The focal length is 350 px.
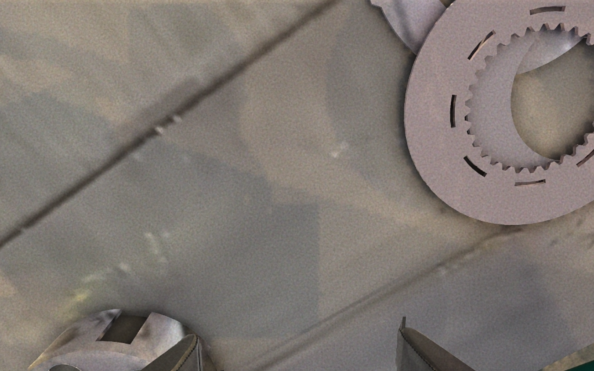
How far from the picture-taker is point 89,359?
153 millimetres

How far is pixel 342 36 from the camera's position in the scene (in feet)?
0.479

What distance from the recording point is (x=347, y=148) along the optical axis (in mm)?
158

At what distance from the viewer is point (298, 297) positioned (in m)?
0.178

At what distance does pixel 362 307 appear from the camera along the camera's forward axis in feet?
0.589

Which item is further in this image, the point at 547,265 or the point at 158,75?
the point at 547,265

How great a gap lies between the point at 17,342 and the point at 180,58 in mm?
172

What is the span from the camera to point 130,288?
17.7cm

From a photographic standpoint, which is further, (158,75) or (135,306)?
(135,306)

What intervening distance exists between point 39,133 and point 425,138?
0.554 feet

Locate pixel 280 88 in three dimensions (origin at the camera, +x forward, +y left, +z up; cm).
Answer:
(15.2, 0.7, 4.1)

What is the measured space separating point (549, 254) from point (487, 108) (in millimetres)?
81

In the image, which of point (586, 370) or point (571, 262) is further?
point (586, 370)

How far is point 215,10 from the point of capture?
144 mm

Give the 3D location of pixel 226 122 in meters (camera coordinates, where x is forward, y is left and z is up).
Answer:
(0.155, 0.031, 0.028)

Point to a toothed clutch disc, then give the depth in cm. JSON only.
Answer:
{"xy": [431, 91], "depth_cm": 14.4}

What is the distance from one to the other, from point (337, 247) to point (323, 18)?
0.102 meters

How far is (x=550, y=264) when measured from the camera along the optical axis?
0.173 m
